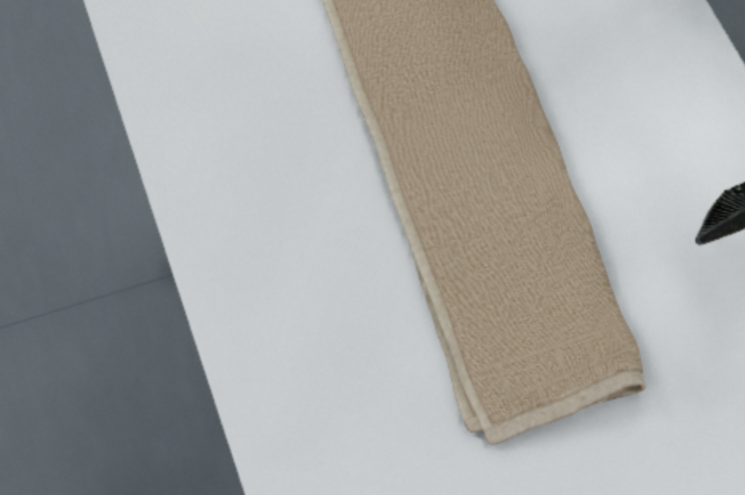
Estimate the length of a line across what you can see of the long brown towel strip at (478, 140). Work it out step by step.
Actual size ≈ 16.7 cm
Endpoints: (384, 172), (546, 118)
Size in pixels = √((546 - 384)² + (172 - 118)²) = 171 px
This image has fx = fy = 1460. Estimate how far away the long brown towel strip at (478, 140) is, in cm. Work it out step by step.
Distance = focal length · actual size / size in pixels = 1460 · 16.7 / 171 = 142.6 cm
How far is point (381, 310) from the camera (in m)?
1.352
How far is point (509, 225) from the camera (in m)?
1.376
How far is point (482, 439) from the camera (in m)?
1.286
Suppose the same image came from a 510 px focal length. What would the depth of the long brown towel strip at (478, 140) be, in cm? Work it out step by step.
Distance = focal length · actual size / size in pixels = 510 · 16.7 / 171 = 49.8 cm
